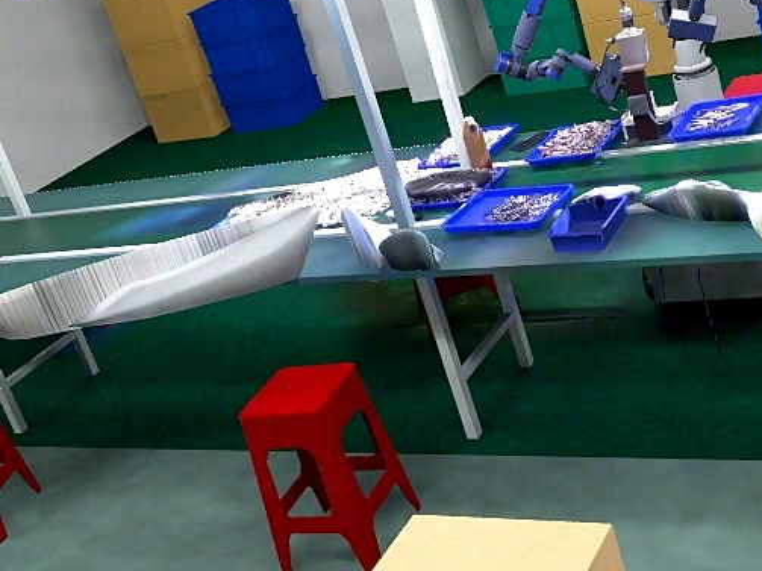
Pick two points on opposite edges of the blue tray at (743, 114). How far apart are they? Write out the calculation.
Physical size ~ 26.9 cm
Edges: (675, 124), (758, 113)
Apparent size = sqrt((758 - 675)**2 + (124 - 113)**2) = 84 px
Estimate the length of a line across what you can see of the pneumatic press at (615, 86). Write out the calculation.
Physical size ~ 17.4 cm
Edges: (595, 89), (648, 83)
Apparent size = sqrt((648 - 595)**2 + (89 - 83)**2) = 53 px
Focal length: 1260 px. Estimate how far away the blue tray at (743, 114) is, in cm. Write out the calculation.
Depth = focal length * physical size / apparent size = 1260 * 26.9 / 84 = 403.5 cm
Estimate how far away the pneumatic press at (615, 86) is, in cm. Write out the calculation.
Depth = focal length * physical size / apparent size = 1260 * 17.4 / 53 = 413.7 cm
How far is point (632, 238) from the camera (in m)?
3.434
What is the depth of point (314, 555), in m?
3.857
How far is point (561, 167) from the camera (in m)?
4.129
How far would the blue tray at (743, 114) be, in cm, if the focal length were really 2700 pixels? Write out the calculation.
Depth = focal length * physical size / apparent size = 2700 * 26.9 / 84 = 864.6 cm
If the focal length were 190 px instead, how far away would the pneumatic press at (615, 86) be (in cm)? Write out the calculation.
Depth = focal length * physical size / apparent size = 190 * 17.4 / 53 = 62.4 cm
